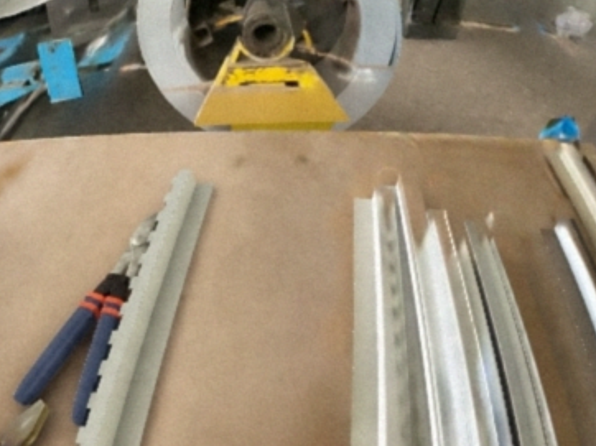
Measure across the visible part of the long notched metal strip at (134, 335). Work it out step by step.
True span ≈ 4.6 cm
Endpoints: (115, 330), (166, 344)
Span in pixels = sqrt((166 - 115)^2 + (344 - 330)^2) = 53 px
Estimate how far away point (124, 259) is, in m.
0.47
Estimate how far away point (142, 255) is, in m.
0.46
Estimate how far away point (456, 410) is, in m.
0.34
